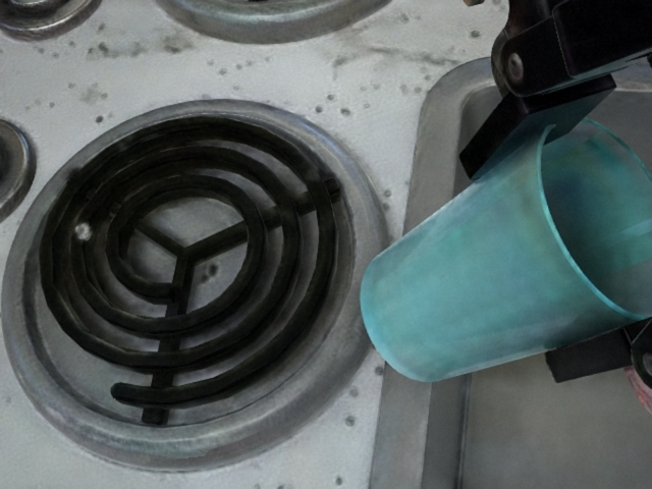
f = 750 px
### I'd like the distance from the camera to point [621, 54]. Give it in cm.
10cm

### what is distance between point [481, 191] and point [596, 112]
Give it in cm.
13cm

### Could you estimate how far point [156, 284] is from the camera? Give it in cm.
24cm

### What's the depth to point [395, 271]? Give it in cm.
19cm

